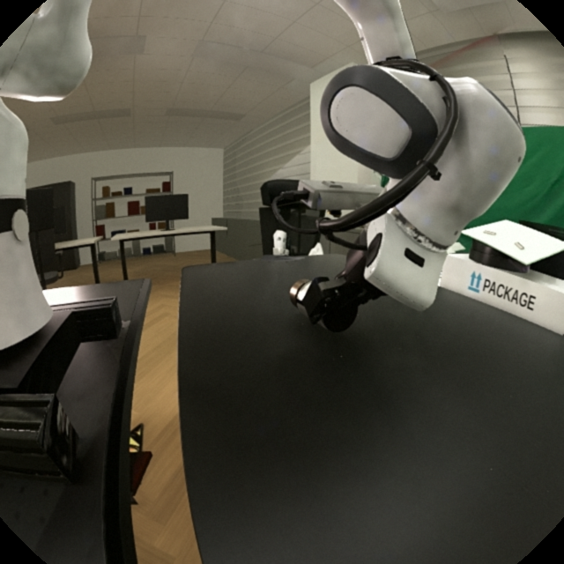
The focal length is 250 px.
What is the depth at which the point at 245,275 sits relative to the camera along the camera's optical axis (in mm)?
744

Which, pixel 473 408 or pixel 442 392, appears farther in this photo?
pixel 442 392

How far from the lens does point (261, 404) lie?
24.0 centimetres

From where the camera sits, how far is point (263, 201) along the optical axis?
1632mm

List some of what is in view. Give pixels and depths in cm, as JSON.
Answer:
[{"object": "white board", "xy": [519, 248], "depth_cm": 42.6}]

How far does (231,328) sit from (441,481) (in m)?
0.361

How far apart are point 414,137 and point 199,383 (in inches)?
12.42

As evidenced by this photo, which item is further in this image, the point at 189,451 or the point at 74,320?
the point at 74,320

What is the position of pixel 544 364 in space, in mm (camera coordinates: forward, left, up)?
(233, -422, -133)

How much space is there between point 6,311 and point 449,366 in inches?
20.52

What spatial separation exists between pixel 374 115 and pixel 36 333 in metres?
0.411

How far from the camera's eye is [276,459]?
172 mm

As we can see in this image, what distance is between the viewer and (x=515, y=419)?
0.537 ft

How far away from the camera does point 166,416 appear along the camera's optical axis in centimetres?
104.6

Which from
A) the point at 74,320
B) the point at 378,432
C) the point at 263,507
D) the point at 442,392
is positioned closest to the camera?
the point at 263,507

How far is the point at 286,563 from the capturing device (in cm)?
8.4

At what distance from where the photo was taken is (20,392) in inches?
4.50

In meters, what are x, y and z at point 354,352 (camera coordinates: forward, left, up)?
(0.338, -0.103, -0.099)
